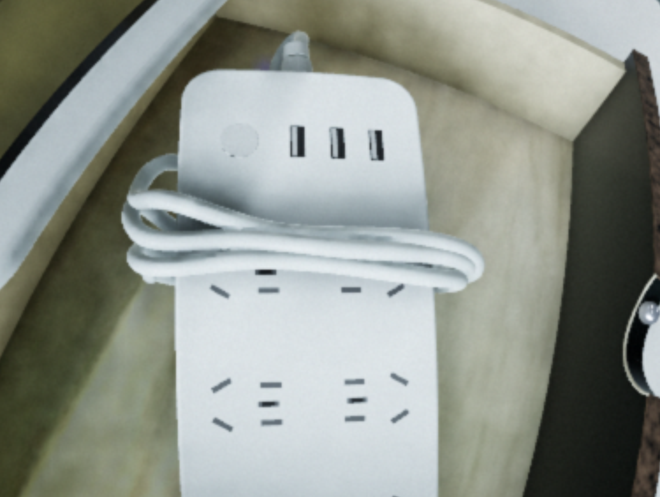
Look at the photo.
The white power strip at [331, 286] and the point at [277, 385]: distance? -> 3.5 cm.
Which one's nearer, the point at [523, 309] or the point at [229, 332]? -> The point at [229, 332].
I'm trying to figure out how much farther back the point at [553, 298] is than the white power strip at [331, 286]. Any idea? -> 7.0 cm.
